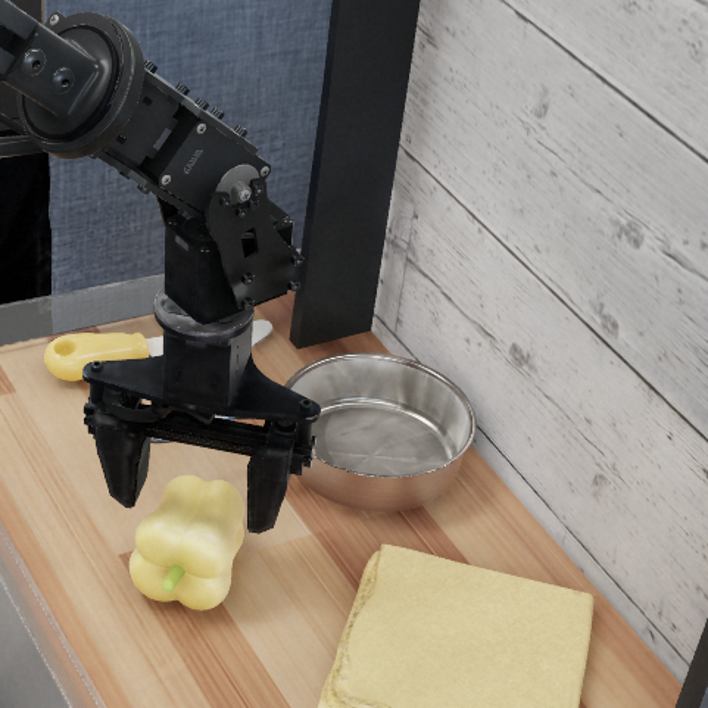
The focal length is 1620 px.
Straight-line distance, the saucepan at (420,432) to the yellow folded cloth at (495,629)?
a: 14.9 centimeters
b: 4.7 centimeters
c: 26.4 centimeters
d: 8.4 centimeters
a
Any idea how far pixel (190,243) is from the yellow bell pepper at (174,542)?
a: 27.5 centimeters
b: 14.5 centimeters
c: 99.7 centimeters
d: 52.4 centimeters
b
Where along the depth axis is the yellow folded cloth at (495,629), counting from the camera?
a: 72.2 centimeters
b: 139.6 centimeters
a
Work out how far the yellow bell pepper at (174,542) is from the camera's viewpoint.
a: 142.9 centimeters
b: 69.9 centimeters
b
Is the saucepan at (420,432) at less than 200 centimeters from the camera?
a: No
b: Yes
b
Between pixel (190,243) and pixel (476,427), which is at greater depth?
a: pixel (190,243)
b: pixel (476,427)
b
